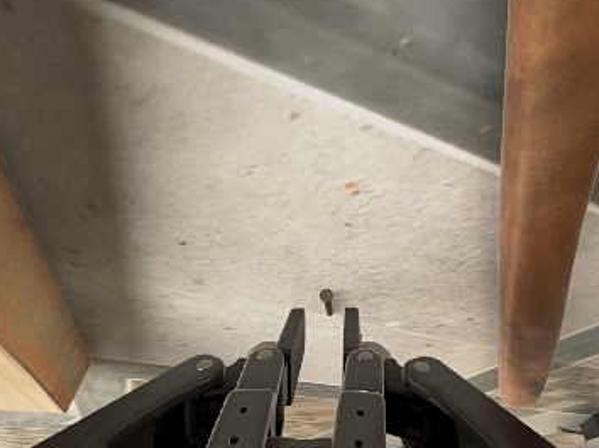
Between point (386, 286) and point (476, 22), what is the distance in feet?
0.393

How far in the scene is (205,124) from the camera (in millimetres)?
93

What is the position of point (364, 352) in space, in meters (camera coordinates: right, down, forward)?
(0.024, 0.044, 0.117)

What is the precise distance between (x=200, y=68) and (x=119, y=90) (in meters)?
0.023

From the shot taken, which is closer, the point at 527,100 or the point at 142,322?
the point at 527,100

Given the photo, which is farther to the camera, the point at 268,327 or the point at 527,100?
the point at 268,327

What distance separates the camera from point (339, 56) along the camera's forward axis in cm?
7.3

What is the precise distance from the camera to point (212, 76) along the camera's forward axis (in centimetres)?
8.2

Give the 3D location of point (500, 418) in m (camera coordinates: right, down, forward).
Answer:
(0.052, 0.050, 0.084)

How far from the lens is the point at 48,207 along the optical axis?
130 millimetres

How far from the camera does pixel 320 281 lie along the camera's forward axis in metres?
0.158

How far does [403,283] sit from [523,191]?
8.4 centimetres

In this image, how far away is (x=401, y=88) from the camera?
7.8 cm

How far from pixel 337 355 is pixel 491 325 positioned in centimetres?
10.4

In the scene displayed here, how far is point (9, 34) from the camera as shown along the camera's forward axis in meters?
0.080

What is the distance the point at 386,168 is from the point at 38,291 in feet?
0.518

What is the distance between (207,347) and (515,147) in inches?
8.71

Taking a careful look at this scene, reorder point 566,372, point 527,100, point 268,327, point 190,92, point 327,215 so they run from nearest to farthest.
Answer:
point 527,100 → point 190,92 → point 327,215 → point 268,327 → point 566,372

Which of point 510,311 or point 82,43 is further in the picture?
point 510,311

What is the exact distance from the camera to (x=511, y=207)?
0.086 meters

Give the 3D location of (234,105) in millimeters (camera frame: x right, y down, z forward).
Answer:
(-16, -32, 88)

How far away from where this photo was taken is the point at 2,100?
3.73 inches

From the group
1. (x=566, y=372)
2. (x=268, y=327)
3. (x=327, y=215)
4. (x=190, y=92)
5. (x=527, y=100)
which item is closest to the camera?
(x=527, y=100)
